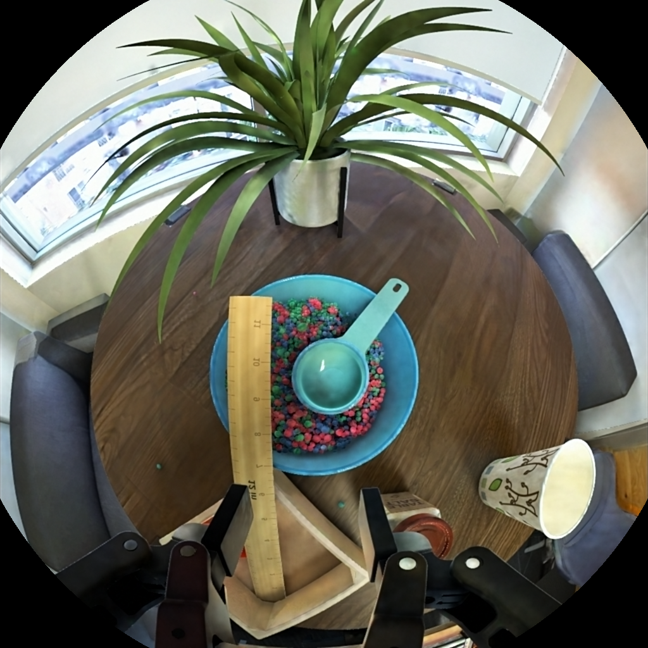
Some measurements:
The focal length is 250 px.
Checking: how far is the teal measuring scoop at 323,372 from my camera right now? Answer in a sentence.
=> In camera coordinates, the teal measuring scoop at 323,372 has a depth of 22.7 cm.
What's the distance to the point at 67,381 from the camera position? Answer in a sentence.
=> From the lens, the point at 67,381 is about 69.7 cm away.
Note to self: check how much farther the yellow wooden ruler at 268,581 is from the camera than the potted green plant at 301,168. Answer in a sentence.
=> The distance from the camera to the yellow wooden ruler at 268,581 exceeds that to the potted green plant at 301,168 by 2.1 cm.
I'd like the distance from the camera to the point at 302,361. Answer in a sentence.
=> The point at 302,361 is at a depth of 21.0 cm.
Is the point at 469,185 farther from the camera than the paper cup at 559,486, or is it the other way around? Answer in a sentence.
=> Of the pair the point at 469,185 and the paper cup at 559,486, the one farther out is the point at 469,185.
